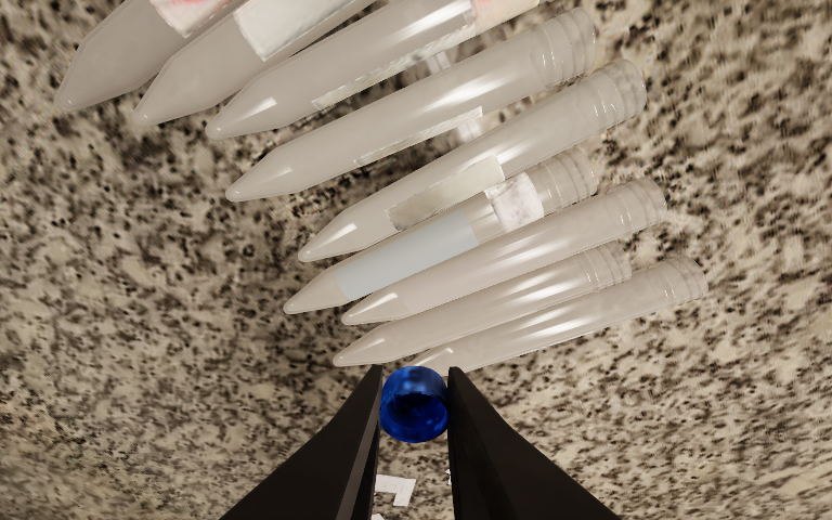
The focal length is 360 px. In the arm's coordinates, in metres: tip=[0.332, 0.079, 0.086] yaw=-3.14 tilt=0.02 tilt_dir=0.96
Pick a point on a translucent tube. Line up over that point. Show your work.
Translucent tube: pixel (182, 94)
Spot straight below the gripper: (415, 303)
Error right in the picture ≈ -0.069 m
Error up in the picture ≈ 0.076 m
Picture right, in the arm's axes = (cos(yaw), sin(yaw)) = (cos(-3.14), sin(-3.14)) = (-1.000, -0.002)
Picture up, in the arm's axes = (-sin(yaw), cos(yaw)) = (0.002, -1.000)
Move = error right * picture right + error up * picture up = -0.069 * (-1.000, -0.002) + 0.076 * (0.002, -1.000) = (0.069, -0.076) m
Target = tip + move = (0.332, 0.079) + (0.069, -0.076) = (0.401, 0.003) m
Length of the move = sqrt(0.069^2 + (-0.076)^2) = 0.103 m
Lined up already (within 0.02 m)? 0.103 >= 0.02, so no
